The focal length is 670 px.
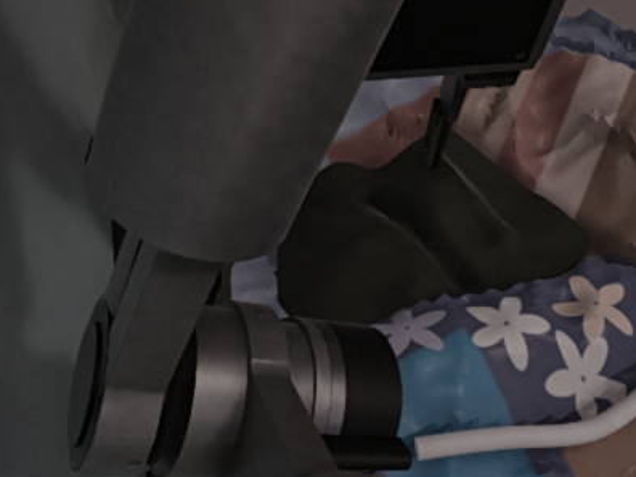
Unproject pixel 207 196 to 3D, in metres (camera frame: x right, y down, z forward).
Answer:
(-0.026, -0.010, 0.162)

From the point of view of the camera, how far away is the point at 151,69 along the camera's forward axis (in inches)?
5.92

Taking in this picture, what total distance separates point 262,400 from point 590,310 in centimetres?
24.8

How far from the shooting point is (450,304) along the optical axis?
38.7 centimetres

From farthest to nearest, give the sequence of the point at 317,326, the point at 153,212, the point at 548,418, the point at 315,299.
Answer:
1. the point at 315,299
2. the point at 548,418
3. the point at 317,326
4. the point at 153,212

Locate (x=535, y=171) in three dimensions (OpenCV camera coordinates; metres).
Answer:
(0.164, -0.051, 0.491)

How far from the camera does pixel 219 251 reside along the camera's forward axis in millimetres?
173

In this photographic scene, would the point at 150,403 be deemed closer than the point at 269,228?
No

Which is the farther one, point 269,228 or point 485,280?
point 485,280

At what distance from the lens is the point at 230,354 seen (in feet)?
0.760

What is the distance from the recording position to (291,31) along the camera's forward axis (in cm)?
13.9

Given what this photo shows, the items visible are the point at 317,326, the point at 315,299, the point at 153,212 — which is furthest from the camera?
the point at 315,299

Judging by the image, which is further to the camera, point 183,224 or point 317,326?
point 317,326

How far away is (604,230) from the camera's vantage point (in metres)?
0.452

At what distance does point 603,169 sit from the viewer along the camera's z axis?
18.55 inches

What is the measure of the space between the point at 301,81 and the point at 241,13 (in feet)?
0.064

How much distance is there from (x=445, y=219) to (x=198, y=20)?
0.310m

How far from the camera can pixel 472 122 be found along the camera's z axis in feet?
1.694

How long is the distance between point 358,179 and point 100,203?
33.0cm

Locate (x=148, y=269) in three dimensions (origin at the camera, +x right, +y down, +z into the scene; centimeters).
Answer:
(-4.6, 0.8, 18.5)

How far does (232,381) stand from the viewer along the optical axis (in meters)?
0.228

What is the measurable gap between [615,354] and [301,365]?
0.225 metres

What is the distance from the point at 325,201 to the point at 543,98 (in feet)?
0.642
